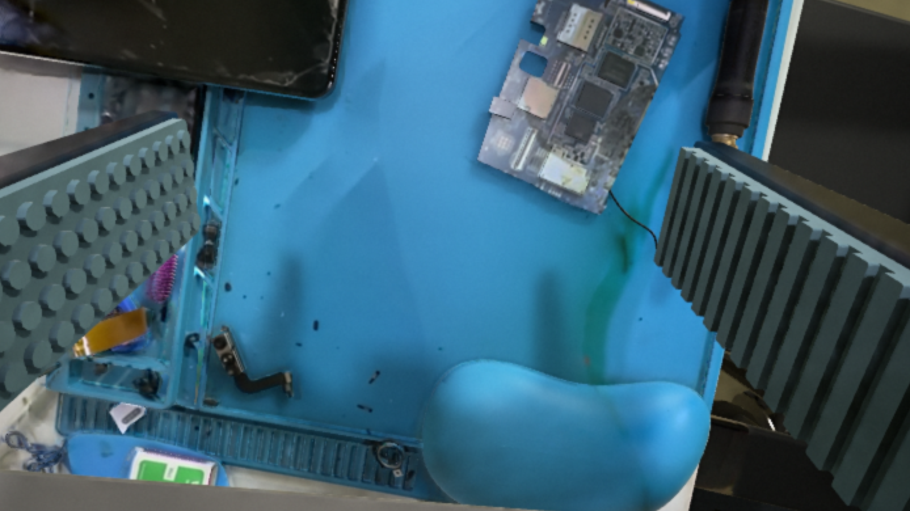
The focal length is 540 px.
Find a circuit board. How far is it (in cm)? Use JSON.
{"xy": [568, 110], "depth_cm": 23.7}
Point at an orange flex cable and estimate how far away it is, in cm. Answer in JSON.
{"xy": [131, 326], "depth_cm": 24.7}
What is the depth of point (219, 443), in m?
0.255
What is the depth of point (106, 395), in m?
0.245
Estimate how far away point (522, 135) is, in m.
0.238
